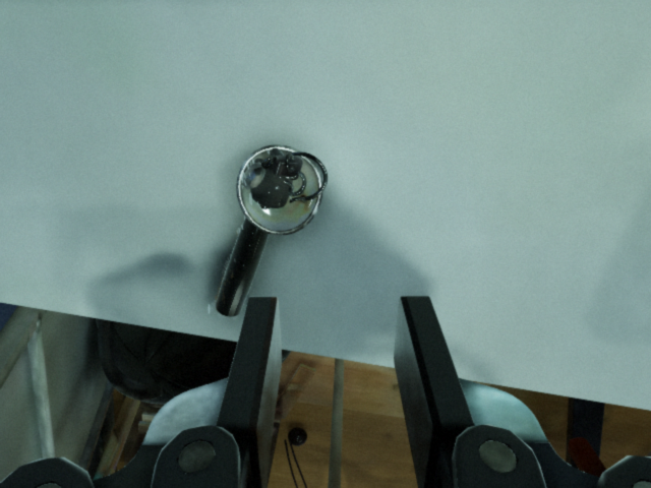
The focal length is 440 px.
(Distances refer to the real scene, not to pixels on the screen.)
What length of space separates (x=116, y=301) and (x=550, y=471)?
0.175 metres

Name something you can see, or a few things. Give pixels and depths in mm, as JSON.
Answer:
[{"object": "black key fob", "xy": [268, 190], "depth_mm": 150}]

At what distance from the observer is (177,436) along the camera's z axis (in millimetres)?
66

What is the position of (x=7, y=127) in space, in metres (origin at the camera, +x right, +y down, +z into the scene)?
(-0.110, -0.040, 0.151)

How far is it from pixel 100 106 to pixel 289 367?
3.752 feet

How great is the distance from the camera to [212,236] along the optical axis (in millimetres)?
173

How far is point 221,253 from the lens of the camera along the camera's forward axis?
0.580 feet

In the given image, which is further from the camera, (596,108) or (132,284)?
(132,284)

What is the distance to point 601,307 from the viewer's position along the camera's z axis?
191 millimetres

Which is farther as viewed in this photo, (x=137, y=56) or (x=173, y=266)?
(x=173, y=266)

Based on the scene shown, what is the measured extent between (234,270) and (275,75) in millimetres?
72

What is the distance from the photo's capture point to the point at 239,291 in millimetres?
173

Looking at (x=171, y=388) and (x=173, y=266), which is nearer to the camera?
(x=173, y=266)

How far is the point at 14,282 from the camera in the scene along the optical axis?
7.24 inches

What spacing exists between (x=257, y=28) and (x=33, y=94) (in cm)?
7.9

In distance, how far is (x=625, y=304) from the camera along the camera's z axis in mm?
190

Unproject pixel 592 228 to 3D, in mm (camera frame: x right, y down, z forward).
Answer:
(104, -6, 171)

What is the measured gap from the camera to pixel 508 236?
17.3 centimetres
